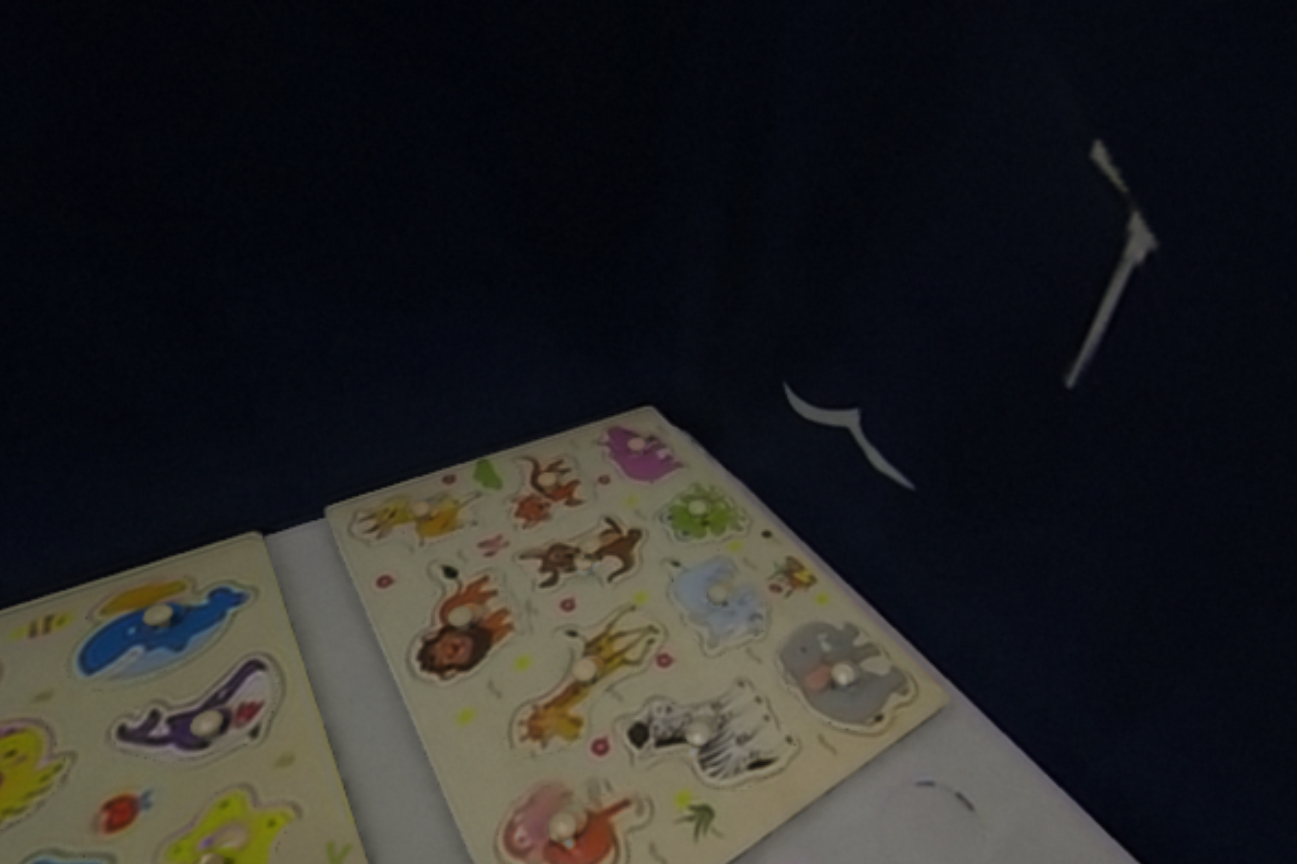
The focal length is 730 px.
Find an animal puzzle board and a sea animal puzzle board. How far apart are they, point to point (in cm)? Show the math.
Animal puzzle board: at (394, 600), depth ≈ 38.4 cm
Sea animal puzzle board: at (33, 648), depth ≈ 34.4 cm
Offset in the image plane ≈ 15.1 cm
Depth offset = 38.4 − 34.4 = 4.0 cm
Distance = √(offset in the image plane² + depth offset²) = √(15.1² + 4.0²) = 15.6 cm
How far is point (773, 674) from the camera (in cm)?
37.1
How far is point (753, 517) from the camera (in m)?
0.458
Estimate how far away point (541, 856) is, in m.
0.294
